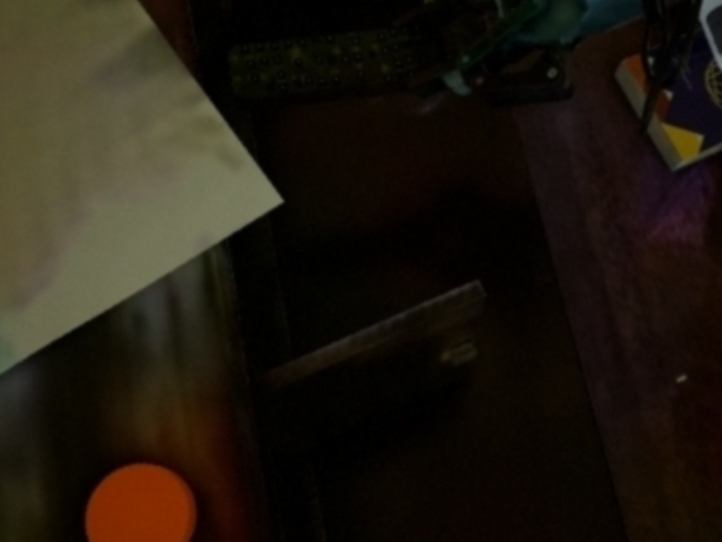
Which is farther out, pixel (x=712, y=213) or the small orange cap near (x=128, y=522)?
pixel (x=712, y=213)
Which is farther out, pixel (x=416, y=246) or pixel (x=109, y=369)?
pixel (x=416, y=246)
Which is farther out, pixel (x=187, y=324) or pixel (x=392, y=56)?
pixel (x=392, y=56)
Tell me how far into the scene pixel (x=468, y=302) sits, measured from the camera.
51.4 centimetres
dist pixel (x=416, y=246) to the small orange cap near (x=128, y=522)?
38.3 centimetres
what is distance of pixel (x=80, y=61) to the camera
54.2 centimetres
